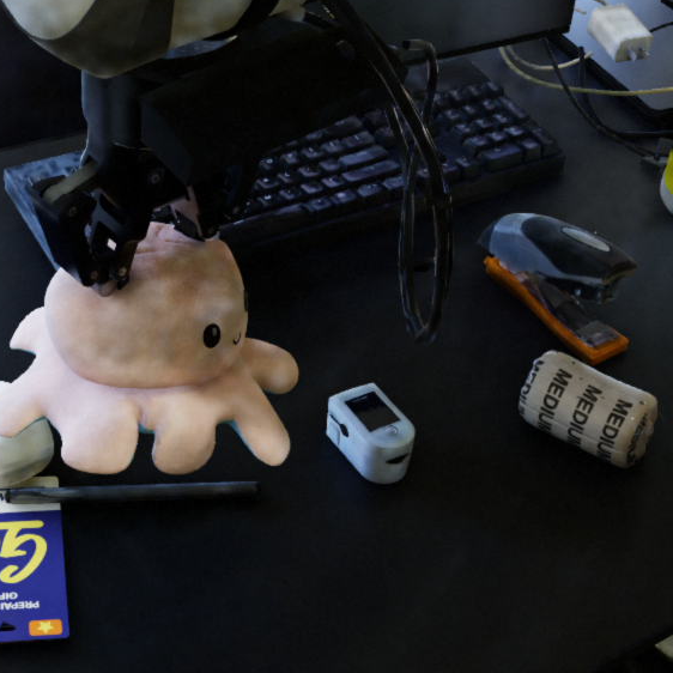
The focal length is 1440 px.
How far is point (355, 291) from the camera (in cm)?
107.2
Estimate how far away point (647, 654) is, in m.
1.185
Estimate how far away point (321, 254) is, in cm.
110.7
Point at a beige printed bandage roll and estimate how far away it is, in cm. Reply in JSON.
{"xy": [581, 392], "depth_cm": 92.5}
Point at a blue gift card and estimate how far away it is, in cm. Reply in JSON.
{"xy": [24, 588], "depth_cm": 83.2}
